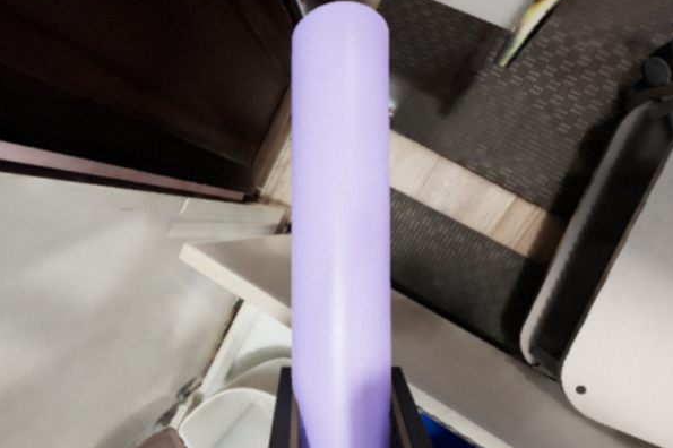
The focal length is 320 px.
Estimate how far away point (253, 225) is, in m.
0.570
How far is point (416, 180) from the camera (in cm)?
72.7
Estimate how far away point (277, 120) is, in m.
0.626
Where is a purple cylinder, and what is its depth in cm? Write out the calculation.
Location: (344, 105)
Endpoints: (292, 292), (390, 292)
Apparent size = 390 - 292 = 98 px
True size ≈ 3.1 cm
Distance from the camera = focal length * true size / apparent size = 320 * 3.1 / 98 = 10.1 cm
